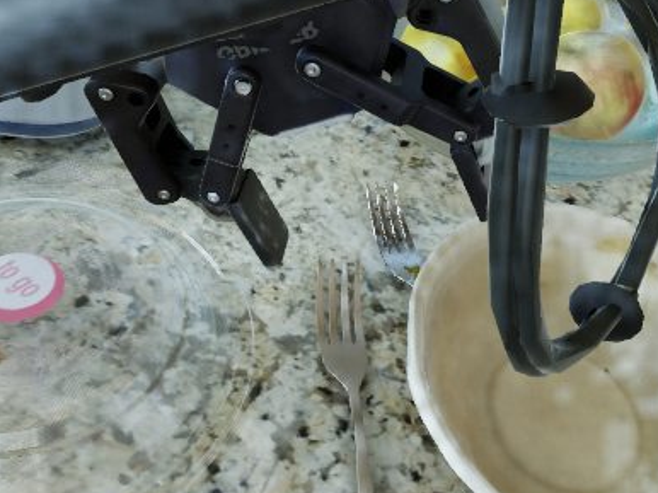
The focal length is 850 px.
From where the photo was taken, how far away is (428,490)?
1.369 feet

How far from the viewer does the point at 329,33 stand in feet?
0.900

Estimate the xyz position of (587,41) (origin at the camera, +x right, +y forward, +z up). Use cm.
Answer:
(17.5, 55.4, 13.8)

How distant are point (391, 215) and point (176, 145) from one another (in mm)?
208

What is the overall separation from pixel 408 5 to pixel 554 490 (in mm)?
266

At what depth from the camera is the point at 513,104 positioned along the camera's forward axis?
119 mm

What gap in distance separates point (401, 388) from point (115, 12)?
0.312 metres

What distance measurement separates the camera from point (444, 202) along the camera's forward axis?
55.5 centimetres

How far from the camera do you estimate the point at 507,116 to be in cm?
11.9

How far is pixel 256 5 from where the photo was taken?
0.564 ft

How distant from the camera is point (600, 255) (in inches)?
18.69

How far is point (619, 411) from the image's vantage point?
455mm

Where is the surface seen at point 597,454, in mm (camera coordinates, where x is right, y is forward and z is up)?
(139, 436, -107)
